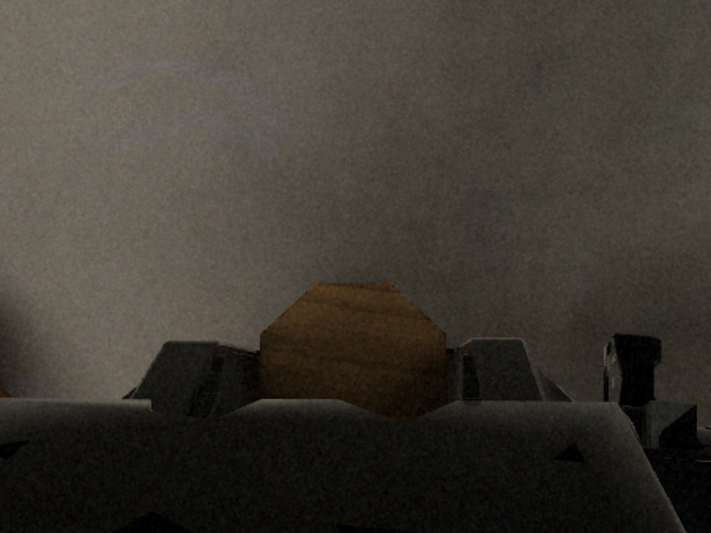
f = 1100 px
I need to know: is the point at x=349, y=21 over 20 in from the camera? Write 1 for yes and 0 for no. 0
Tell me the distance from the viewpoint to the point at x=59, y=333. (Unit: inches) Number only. 12.2
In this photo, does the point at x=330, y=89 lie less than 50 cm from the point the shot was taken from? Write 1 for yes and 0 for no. 1
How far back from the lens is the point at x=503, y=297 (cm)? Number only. 29.6
